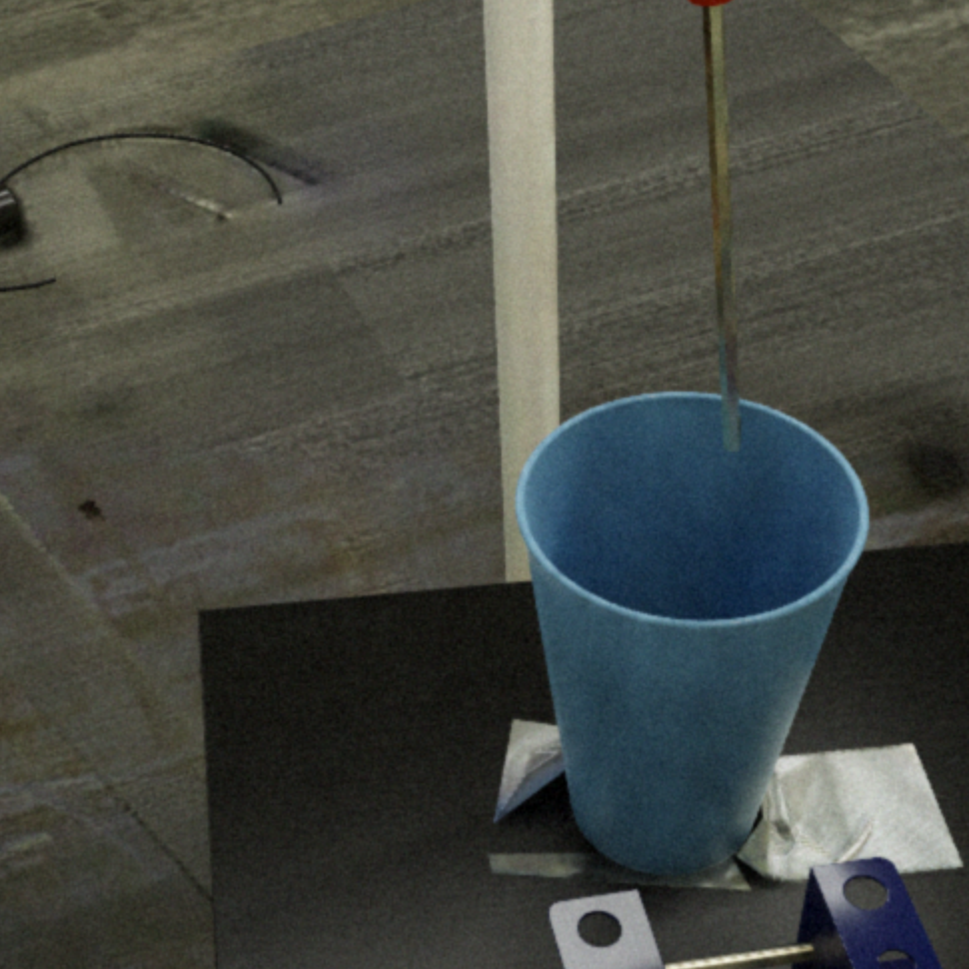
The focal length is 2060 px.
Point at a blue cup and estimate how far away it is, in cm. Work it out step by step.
Position in the image: (682, 598)
Endpoints: (529, 569), (806, 680)
Apparent size = √((806 - 529)² + (680 - 569)²) = 298 px
True size ≈ 8.1 cm
Depth = focal length × true size / apparent size = 2060 × 8.1 / 298 = 56.0 cm
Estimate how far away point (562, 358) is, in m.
2.277
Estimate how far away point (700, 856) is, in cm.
60.8
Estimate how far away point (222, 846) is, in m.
0.644
